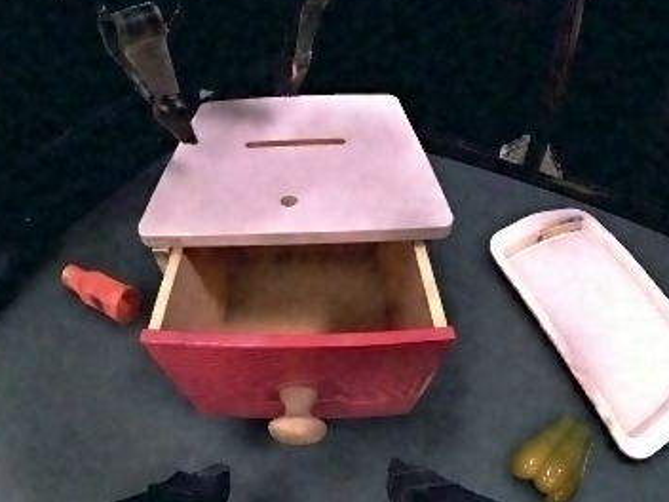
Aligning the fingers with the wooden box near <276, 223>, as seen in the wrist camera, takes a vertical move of 8 cm up.
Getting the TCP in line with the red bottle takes 16 cm to the left and 3 cm up.
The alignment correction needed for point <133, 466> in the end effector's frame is 10 cm to the left and 7 cm down.
